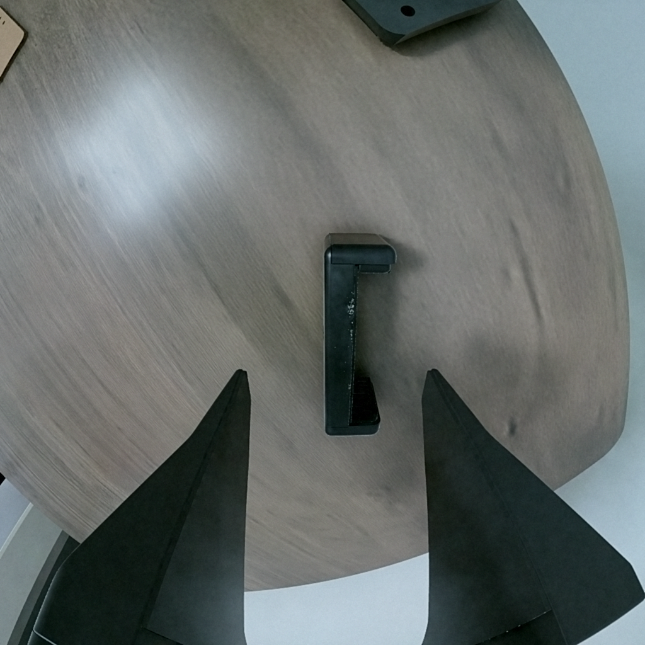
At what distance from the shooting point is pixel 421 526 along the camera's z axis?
227 millimetres

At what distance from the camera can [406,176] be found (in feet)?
0.403

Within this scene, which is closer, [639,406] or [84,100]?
[84,100]

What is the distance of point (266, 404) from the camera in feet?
0.558

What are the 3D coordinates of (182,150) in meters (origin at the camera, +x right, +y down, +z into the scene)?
(-0.062, -0.076, 0.117)

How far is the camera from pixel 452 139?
11.5 centimetres

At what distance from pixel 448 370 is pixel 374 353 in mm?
44

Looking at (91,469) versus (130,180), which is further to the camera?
(91,469)

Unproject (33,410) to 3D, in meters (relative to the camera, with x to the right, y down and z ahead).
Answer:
(-0.248, 0.075, 0.185)

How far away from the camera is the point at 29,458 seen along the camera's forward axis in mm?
217

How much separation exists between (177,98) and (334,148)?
0.076 meters

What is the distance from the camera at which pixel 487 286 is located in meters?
0.142

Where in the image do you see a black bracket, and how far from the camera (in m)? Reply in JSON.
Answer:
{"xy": [356, 419], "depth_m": 0.130}

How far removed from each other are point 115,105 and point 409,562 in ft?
1.415

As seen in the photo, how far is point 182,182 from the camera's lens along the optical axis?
0.123 m

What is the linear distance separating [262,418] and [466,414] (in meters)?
0.131

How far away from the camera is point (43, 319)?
15.0 cm

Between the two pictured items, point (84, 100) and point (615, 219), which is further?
point (615, 219)
